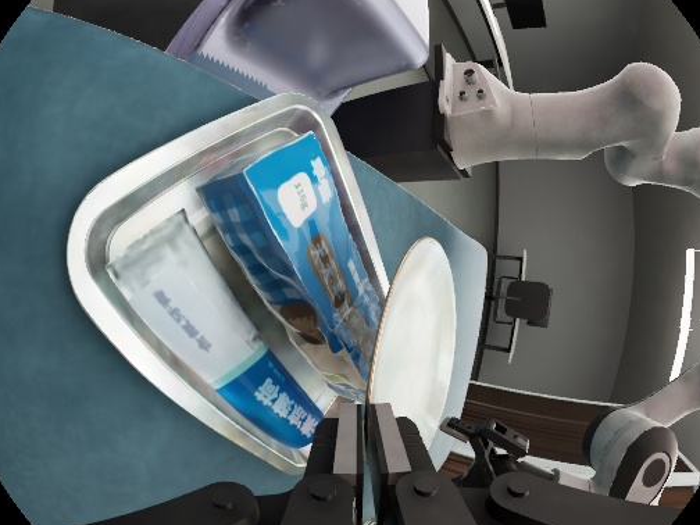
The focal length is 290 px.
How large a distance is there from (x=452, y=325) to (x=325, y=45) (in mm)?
336

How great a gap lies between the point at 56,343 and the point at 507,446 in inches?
14.27

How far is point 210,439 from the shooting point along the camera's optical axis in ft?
0.457

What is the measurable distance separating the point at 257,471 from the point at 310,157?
21.8 centimetres

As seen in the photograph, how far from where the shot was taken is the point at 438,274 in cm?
17.2

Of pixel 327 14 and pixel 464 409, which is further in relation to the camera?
pixel 464 409

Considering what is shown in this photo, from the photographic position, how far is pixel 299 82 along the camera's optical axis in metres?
0.355

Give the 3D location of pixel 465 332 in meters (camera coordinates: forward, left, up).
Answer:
(0.632, -0.278, -0.168)

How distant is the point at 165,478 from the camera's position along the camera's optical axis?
0.363 feet

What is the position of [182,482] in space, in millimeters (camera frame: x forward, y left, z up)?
(119, 105, -138)

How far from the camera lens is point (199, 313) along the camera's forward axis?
11.8cm

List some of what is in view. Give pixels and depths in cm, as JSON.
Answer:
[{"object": "blue box", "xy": [289, 257], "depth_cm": 11.6}, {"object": "plate", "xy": [413, 309], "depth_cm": 15.1}]

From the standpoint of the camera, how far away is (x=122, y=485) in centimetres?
8.7

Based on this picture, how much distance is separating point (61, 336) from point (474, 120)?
49.2cm

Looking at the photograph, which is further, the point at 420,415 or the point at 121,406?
the point at 420,415

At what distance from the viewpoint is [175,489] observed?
114mm

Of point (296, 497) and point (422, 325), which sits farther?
point (422, 325)

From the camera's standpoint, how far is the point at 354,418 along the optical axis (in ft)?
0.241
